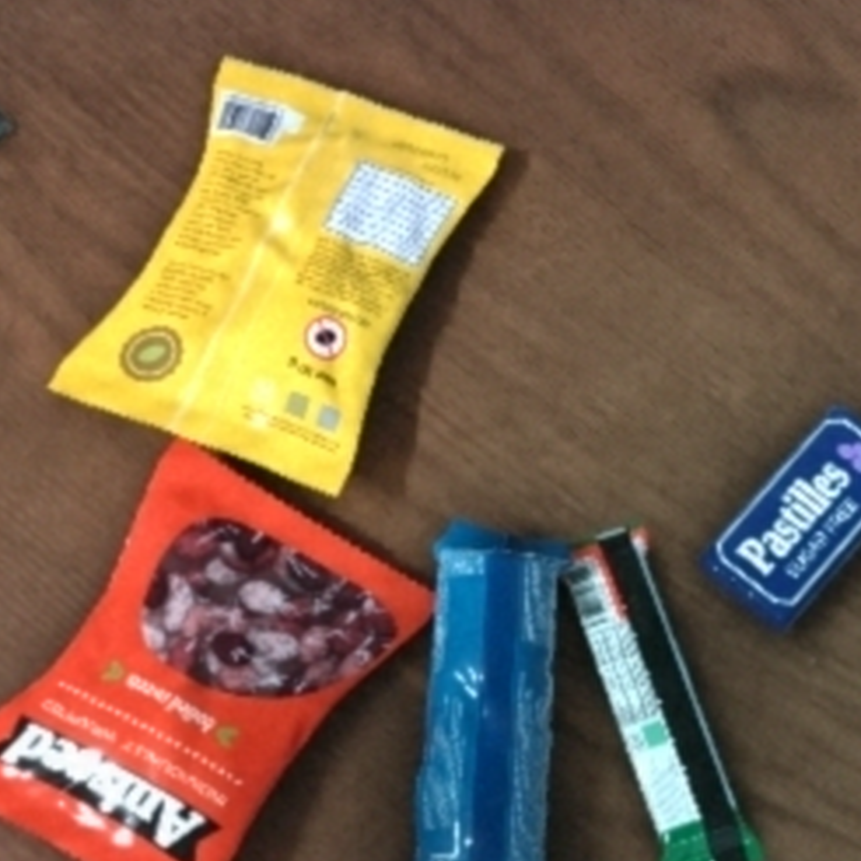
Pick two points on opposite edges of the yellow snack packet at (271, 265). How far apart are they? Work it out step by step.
Real span ≈ 9.5 cm
Opposite edges: (175, 219), (395, 325)
Apparent span = √((395 − 175)² + (325 − 219)²) = 244 px
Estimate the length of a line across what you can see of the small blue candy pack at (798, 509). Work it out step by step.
Real span ≈ 4.1 cm
Opposite edges: (766, 482), (850, 554)
Apparent span = √((850 − 766)² + (554 − 482)²) = 111 px
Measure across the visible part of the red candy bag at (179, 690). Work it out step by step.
Real span ≈ 14.7 cm
Opposite edges: (62, 846), (310, 518)
Apparent span = √((310 − 62)² + (846 − 518)²) = 411 px
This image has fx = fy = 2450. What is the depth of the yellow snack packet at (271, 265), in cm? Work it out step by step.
Distance = focal length × real span / apparent span = 2450 × 9.5 / 244 = 95.4 cm
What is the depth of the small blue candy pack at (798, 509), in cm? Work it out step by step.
Distance = focal length × real span / apparent span = 2450 × 4.1 / 111 = 90.5 cm
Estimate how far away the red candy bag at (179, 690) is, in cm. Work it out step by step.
Distance = focal length × real span / apparent span = 2450 × 14.7 / 411 = 87.6 cm
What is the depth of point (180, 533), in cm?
88.7
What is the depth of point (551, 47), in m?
0.97
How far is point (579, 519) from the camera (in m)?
0.91
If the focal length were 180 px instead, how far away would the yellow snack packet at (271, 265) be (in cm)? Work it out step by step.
Distance = focal length × real span / apparent span = 180 × 9.5 / 244 = 7.0 cm
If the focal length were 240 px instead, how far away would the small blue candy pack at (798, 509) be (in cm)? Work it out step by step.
Distance = focal length × real span / apparent span = 240 × 4.1 / 111 = 8.9 cm
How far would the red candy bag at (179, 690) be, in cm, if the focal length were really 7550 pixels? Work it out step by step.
Distance = focal length × real span / apparent span = 7550 × 14.7 / 411 = 270.0 cm
